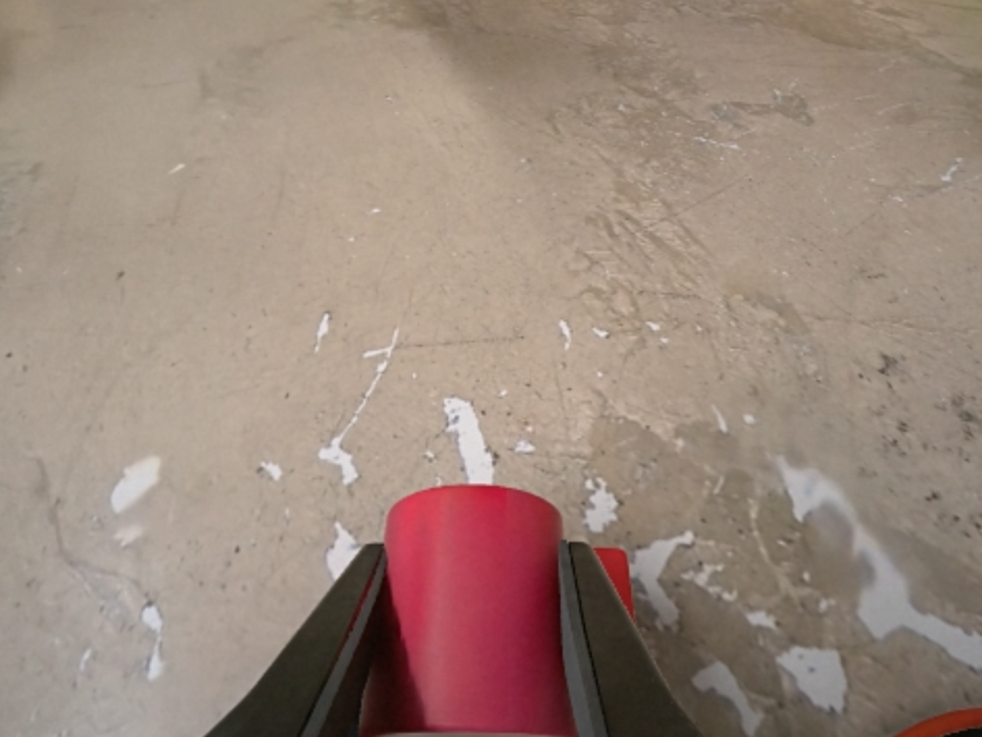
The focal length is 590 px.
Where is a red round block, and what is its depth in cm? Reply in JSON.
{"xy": [478, 659], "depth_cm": 7.3}
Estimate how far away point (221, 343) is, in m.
0.208
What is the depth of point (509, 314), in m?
0.218
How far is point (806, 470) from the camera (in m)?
0.177
